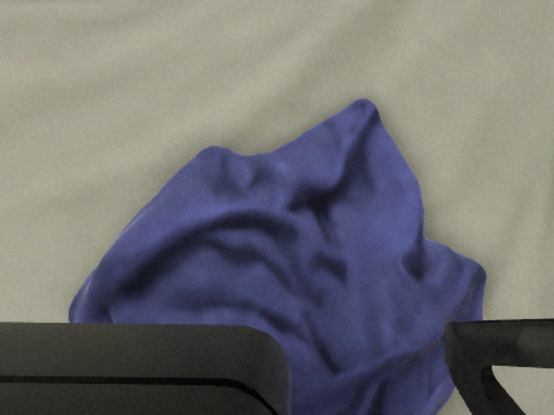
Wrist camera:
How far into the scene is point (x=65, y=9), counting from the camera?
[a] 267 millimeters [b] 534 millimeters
[a]

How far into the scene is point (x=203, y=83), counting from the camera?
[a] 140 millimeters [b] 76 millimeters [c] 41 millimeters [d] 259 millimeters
[d]

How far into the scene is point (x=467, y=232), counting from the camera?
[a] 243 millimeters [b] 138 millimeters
[a]

